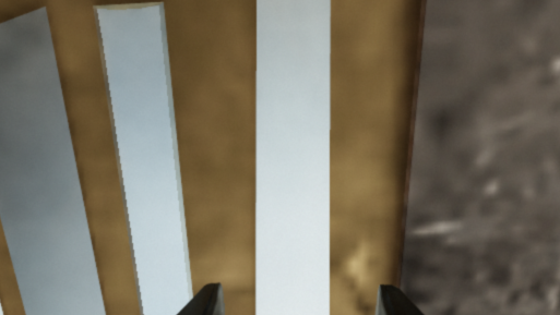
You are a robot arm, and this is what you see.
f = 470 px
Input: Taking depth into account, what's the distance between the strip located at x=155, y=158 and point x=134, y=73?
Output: ~2.4 centimeters
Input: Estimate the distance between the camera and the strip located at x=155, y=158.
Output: ~13.0 centimeters
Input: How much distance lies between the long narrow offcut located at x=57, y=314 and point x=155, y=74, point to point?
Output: ~8.4 centimeters
